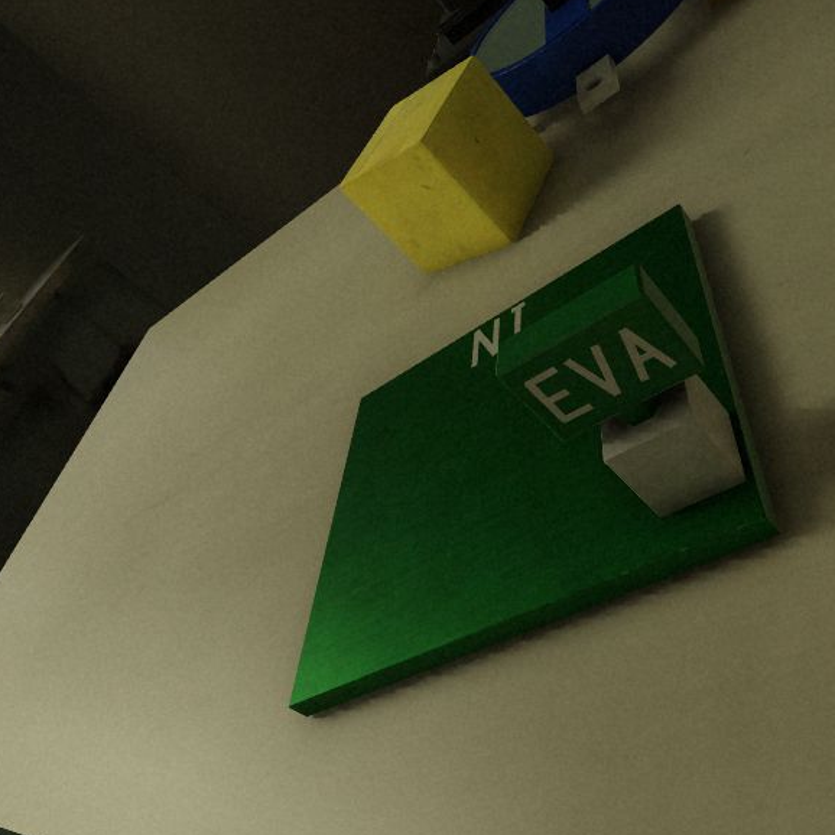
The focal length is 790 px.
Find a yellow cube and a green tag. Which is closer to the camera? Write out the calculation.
Yellow cube: pixel (455, 202), depth ≈ 33.9 cm
Green tag: pixel (650, 345), depth ≈ 15.8 cm
Depths: 15.8 < 33.9
Closer to the camera: green tag
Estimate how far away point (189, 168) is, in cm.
183.0
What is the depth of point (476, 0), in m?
0.53
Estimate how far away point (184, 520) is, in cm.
39.3
